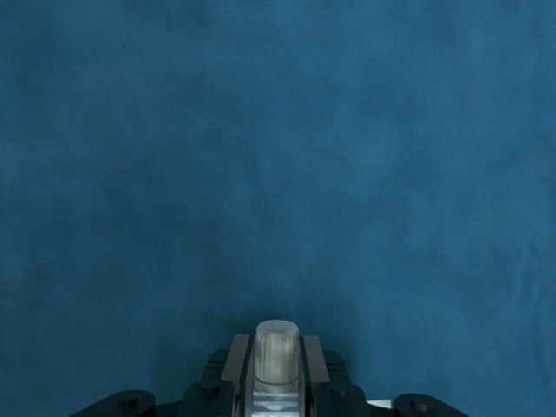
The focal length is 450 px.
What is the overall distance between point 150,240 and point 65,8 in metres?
0.092

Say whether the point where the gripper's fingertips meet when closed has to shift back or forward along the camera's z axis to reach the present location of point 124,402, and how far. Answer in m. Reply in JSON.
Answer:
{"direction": "back", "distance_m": 0.046}

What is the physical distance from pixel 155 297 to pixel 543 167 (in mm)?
159

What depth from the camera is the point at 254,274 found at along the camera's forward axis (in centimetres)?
17.8

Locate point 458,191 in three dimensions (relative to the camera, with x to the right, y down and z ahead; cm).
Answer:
(7.0, -0.7, 17.5)

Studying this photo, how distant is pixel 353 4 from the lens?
168 mm

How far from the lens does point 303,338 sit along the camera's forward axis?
14.8 centimetres

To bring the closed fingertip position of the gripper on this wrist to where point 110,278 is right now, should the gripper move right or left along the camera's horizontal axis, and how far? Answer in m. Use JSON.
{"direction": "left", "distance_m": 0.065}

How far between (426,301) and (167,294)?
0.103 m

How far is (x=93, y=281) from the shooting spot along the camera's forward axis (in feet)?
0.584

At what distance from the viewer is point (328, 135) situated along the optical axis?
173 millimetres

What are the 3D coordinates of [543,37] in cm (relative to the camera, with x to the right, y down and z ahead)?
(10.0, -6.4, 17.0)

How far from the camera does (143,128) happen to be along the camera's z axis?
0.173 metres

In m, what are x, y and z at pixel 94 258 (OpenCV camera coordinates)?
(-0.072, 0.020, 0.177)

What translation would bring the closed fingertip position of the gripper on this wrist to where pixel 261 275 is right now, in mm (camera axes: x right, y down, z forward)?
(-6, -27, 30)

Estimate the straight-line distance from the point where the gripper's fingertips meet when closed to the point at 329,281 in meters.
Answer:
0.044

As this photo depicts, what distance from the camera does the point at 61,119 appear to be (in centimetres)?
17.2

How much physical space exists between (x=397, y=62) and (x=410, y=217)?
59mm

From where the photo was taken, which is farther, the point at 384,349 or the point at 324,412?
the point at 384,349

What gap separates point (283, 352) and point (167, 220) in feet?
0.226

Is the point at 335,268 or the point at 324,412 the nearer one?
the point at 324,412

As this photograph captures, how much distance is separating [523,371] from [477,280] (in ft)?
0.139

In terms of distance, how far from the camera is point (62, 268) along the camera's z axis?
0.178 metres

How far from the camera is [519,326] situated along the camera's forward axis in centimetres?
18.0

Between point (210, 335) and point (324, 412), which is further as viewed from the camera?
point (210, 335)
